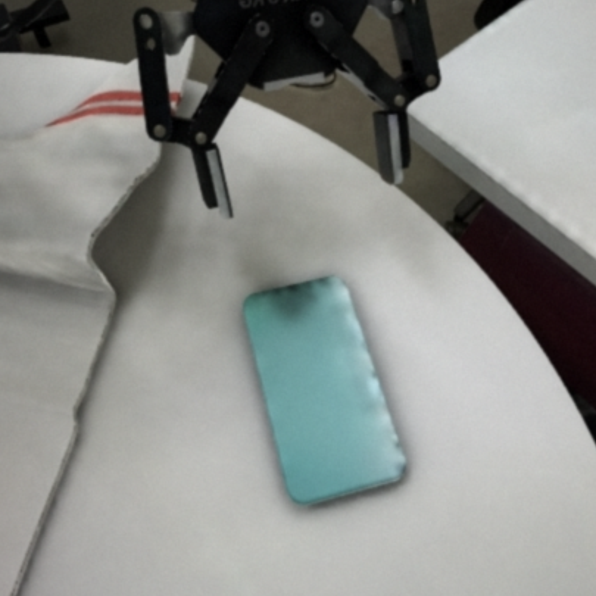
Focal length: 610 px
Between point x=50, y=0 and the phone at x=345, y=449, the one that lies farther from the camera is the phone at x=345, y=449.
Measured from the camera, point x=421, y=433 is 37.0 centimeters away.
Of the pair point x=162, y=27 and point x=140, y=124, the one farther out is point x=140, y=124.
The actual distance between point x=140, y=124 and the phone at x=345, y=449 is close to 26.7 centimeters.
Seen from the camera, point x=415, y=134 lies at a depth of 50.5 centimeters.
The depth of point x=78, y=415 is 38.0 centimeters.
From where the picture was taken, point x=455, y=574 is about 33.4 centimeters away.
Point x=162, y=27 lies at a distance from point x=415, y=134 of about 28.1 centimeters.
